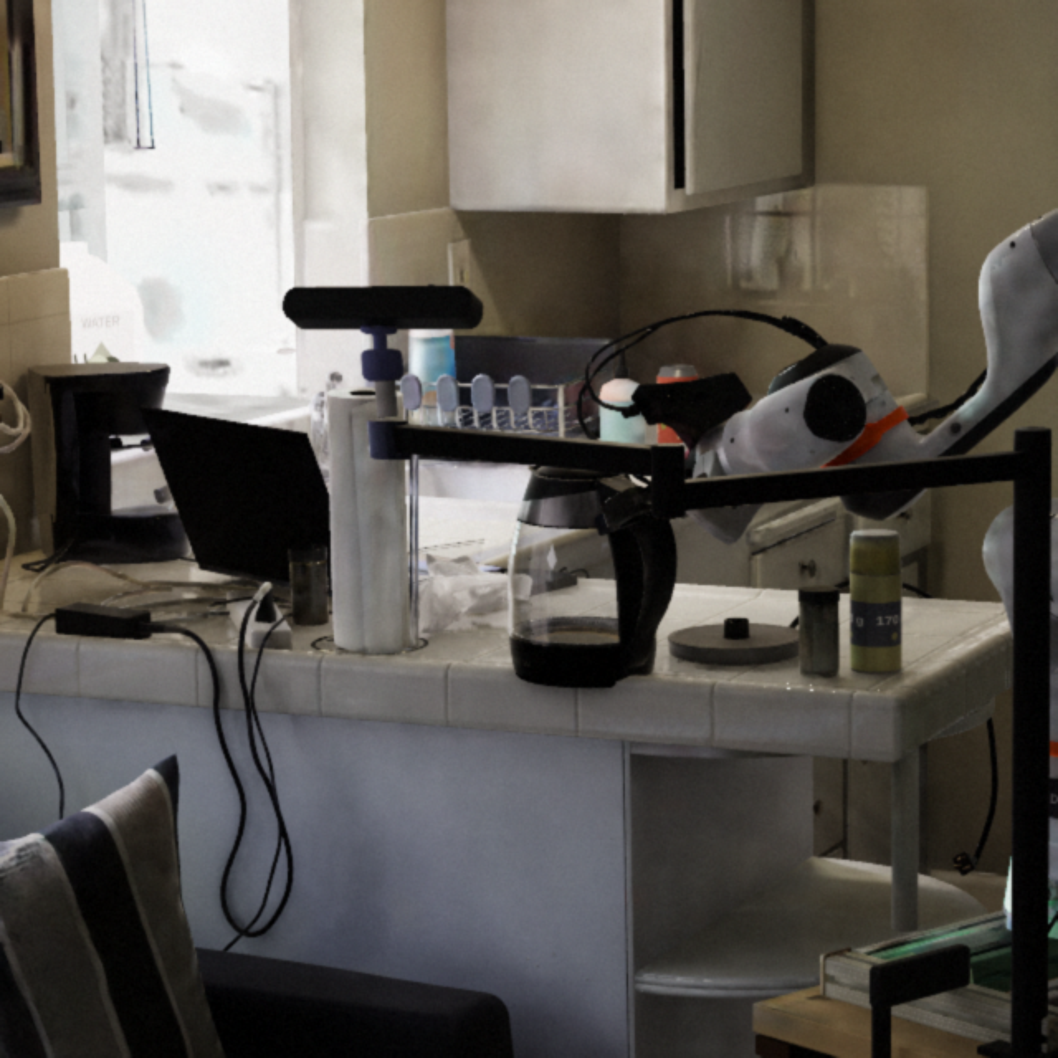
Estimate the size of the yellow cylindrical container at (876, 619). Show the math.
Physical size ≈ 10.6 cm
Edge pixels: (876, 575), (876, 674)
Size in pixels = 674 - 575 = 99 px
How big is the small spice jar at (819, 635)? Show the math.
Physical size ≈ 7.9 cm
Edge pixels: (819, 605), (819, 679)
Size in pixels = 679 - 605 = 74 px
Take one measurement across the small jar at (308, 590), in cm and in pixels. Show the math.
Physical size ≈ 9.5 cm
Edge pixels: (307, 544), (310, 626)
Size in pixels = √((310 - 307)² + (626 - 544)²) = 82 px
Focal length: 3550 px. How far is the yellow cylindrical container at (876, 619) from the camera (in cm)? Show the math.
Depth = focal length · physical size / size in pixels = 3550 · 10.6 / 99 = 380.1 cm
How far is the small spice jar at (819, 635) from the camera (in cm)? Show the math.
Depth = focal length · physical size / size in pixels = 3550 · 7.9 / 74 = 379.0 cm
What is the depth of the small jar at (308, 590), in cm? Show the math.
Depth = focal length · physical size / size in pixels = 3550 · 9.5 / 82 = 411.3 cm
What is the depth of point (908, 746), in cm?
363.9
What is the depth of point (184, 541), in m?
4.602
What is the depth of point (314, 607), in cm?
409.8
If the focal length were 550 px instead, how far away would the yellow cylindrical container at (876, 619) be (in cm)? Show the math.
Depth = focal length · physical size / size in pixels = 550 · 10.6 / 99 = 58.9 cm
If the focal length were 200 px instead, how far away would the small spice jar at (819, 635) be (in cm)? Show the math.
Depth = focal length · physical size / size in pixels = 200 · 7.9 / 74 = 21.4 cm
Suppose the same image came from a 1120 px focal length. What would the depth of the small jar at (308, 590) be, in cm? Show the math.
Depth = focal length · physical size / size in pixels = 1120 · 9.5 / 82 = 129.8 cm
